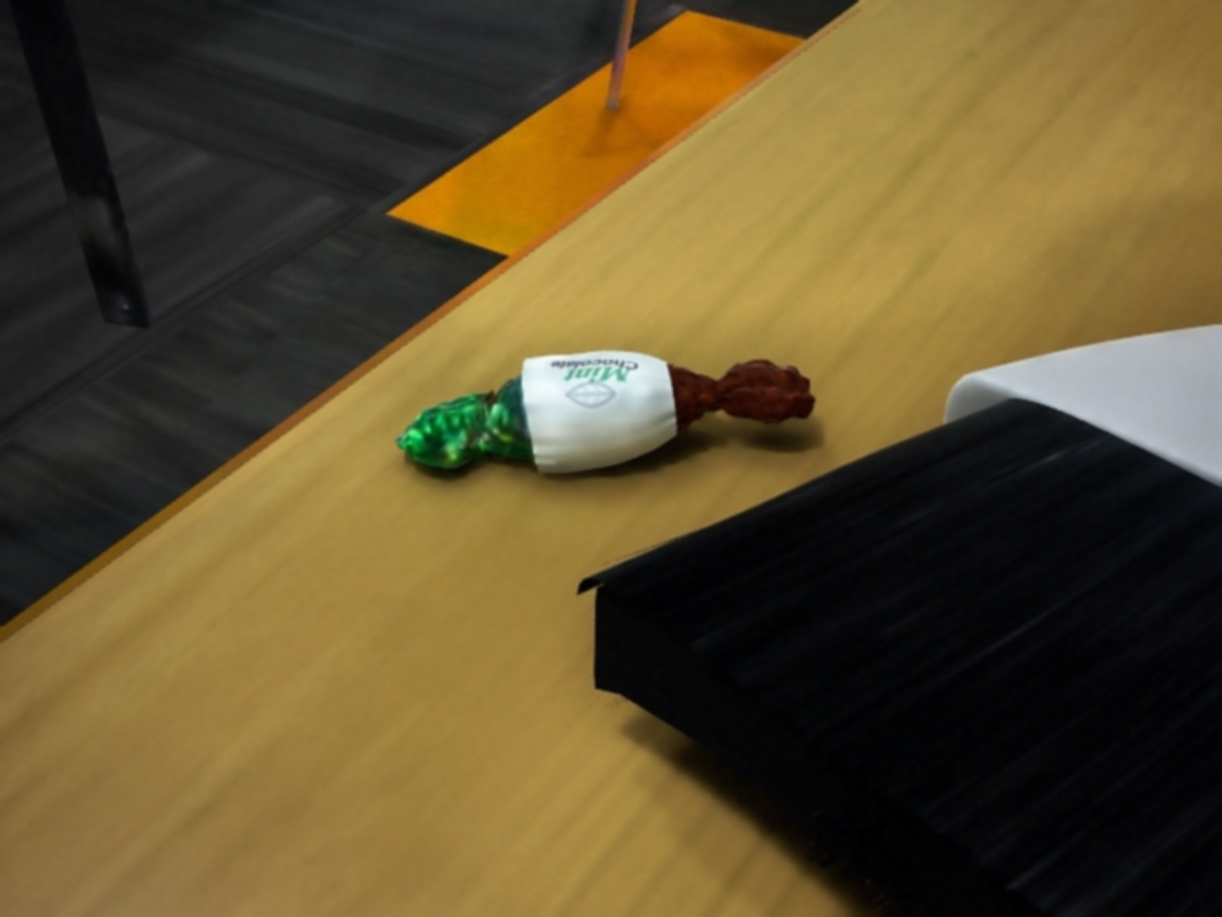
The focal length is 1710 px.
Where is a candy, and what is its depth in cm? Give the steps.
Location: (642, 392)
Endpoints: (407, 426), (809, 393)
Size in pixels = sqrt((809 - 407)^2 + (426 - 393)^2) = 403 px
Real size ≈ 5.8 cm
Depth = focal length * real size / size in pixels = 1710 * 5.8 / 403 = 24.6 cm
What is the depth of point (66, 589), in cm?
22.9
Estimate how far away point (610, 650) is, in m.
0.193
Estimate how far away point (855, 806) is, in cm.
16.8
